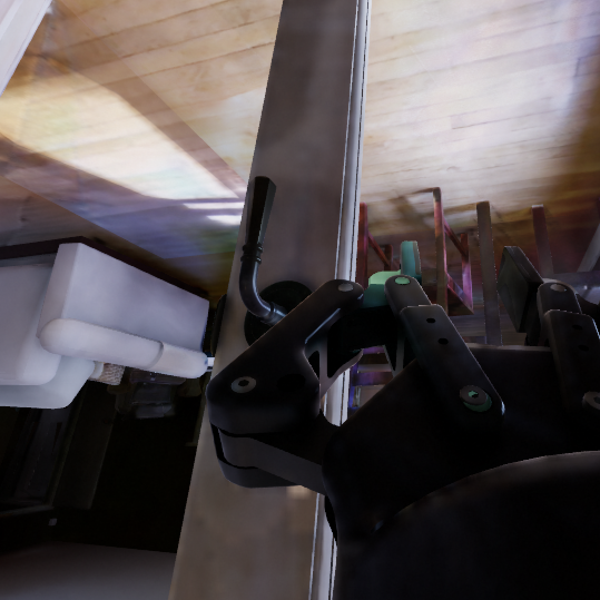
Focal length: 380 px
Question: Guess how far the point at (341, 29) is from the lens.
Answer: The depth is 42.6 centimeters.

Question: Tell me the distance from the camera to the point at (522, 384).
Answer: About 7.8 centimeters.

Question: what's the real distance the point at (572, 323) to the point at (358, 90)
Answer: Roughly 38.4 centimeters in a straight line.

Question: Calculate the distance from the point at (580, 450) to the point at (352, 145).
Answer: Best guess: 35.9 centimeters.

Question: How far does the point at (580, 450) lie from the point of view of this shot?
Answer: It's roughly 6.2 centimeters from the lens.

